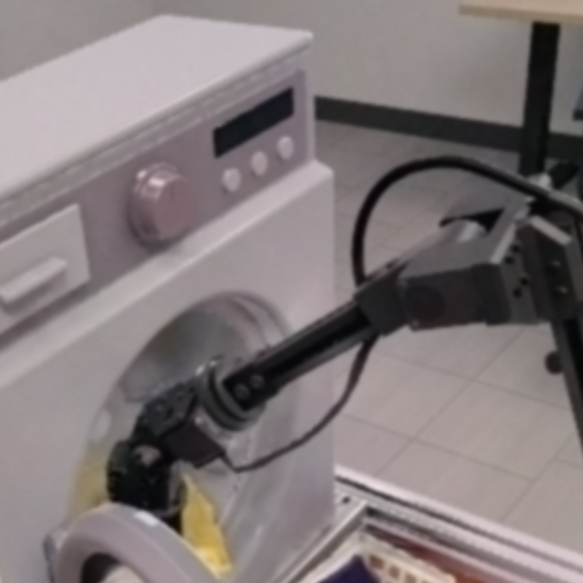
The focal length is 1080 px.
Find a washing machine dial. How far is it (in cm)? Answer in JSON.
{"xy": [159, 212], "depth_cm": 65.6}
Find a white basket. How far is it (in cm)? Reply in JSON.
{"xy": [381, 550], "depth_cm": 93.7}
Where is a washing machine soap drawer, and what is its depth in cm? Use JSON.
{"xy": [11, 269], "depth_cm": 59.7}
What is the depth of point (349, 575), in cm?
92.8
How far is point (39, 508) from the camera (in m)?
0.664
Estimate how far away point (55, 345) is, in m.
0.633
